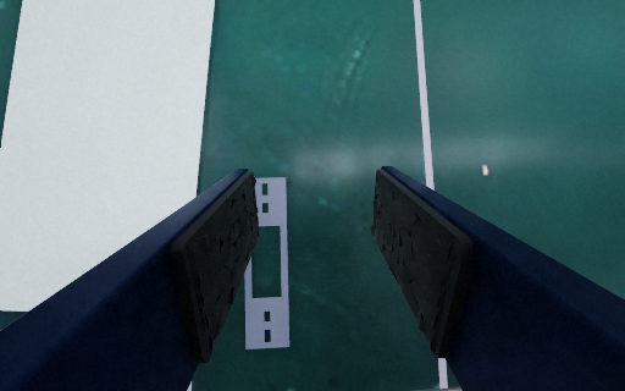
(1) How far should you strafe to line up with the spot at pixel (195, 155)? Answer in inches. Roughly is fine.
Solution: It comes to 2 in to the left.
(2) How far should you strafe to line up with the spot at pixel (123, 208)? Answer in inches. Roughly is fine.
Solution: It comes to 4 in to the left.
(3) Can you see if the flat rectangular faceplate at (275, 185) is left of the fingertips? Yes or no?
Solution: Yes
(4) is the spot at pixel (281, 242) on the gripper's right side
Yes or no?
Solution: No
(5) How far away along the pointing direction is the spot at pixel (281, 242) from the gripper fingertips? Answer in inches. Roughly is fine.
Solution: That'd be 1 in.
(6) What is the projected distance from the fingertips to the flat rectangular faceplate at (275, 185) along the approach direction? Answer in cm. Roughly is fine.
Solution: 4 cm forward.
